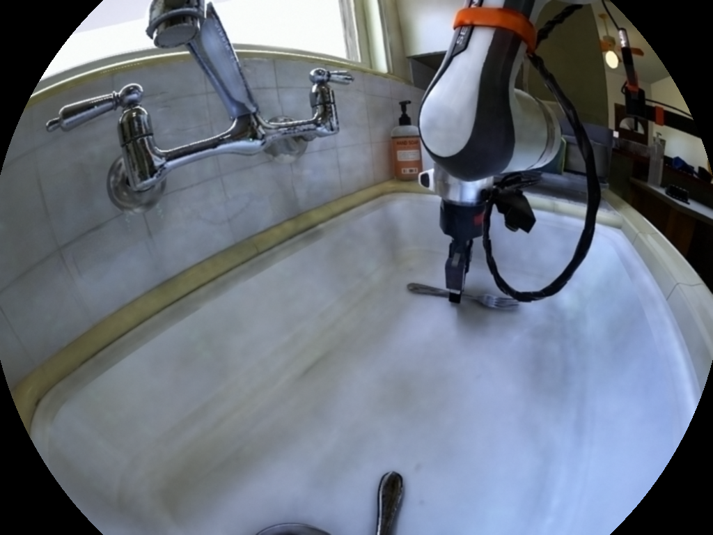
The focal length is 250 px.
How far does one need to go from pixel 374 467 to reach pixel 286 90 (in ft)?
1.618

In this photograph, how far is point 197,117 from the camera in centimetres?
22.0

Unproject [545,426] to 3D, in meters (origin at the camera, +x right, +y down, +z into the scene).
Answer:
(0.217, 0.182, 0.193)

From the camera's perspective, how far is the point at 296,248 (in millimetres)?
360

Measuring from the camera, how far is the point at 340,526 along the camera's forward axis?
5.92 inches

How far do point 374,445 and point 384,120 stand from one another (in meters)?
0.593

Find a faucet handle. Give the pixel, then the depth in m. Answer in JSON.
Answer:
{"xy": [134, 90], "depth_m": 0.099}

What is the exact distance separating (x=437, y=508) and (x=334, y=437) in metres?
0.138

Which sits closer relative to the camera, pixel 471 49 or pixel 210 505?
pixel 471 49

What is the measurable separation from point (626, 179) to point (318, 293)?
1.687m

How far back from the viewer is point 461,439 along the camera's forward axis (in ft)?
0.702

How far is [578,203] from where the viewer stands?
33.3 centimetres

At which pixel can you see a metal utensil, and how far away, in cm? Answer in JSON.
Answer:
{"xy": [491, 299], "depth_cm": 39.9}

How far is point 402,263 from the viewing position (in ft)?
1.718

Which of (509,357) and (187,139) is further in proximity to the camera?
(509,357)

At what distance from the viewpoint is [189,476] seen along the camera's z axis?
0.587 ft

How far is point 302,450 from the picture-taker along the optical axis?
227 millimetres

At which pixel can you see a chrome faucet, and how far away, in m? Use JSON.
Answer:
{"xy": [222, 72], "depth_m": 0.117}

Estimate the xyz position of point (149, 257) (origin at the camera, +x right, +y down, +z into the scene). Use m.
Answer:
(-0.232, -0.011, 0.218)

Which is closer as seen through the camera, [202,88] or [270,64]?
[202,88]
